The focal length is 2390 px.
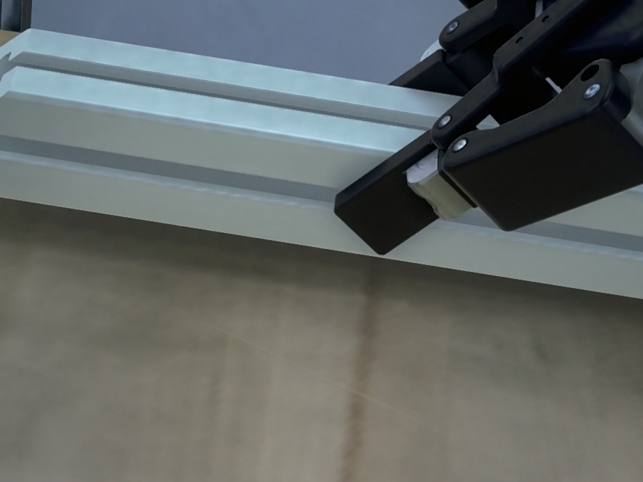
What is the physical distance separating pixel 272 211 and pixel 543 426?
0.324 feet

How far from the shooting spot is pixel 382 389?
2.189ft

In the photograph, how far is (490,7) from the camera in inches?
26.88

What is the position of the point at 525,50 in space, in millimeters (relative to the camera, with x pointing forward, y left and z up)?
(638, -55, 51)

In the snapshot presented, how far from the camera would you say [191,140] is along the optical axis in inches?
26.45

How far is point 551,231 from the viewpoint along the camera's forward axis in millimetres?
691

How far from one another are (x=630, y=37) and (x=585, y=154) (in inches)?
1.34

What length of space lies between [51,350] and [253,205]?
7.1cm

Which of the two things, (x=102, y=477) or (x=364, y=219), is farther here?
(x=364, y=219)

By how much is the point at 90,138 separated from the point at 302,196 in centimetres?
6.4

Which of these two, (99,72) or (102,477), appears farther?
(99,72)

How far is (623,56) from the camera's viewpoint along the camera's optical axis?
0.618 m

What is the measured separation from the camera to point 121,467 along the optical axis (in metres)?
0.629

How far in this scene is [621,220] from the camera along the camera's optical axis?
0.675m

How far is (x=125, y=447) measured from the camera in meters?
0.636

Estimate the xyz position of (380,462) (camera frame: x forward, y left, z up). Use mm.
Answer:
(642, -16, -60)

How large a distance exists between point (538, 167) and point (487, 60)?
8.3 cm

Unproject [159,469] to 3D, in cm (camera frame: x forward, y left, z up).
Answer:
(63.1, 4.3, -6.0)

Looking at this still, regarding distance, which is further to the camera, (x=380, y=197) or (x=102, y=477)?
(x=380, y=197)

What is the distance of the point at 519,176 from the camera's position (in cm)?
62.3

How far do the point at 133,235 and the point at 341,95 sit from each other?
0.077m
